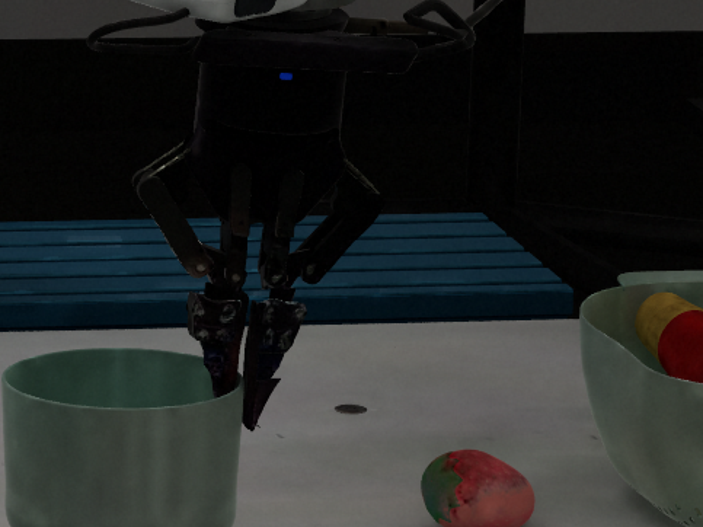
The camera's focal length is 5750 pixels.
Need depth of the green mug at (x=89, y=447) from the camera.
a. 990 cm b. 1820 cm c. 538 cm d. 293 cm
d
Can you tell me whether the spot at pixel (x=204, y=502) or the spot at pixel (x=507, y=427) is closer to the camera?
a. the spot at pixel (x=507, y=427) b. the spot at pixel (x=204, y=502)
b
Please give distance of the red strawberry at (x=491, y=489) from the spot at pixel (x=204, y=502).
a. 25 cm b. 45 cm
a
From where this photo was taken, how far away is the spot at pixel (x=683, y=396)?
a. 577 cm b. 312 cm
b
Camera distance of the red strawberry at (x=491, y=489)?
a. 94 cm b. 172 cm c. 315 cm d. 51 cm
c
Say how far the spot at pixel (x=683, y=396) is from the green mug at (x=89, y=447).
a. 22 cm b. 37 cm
b
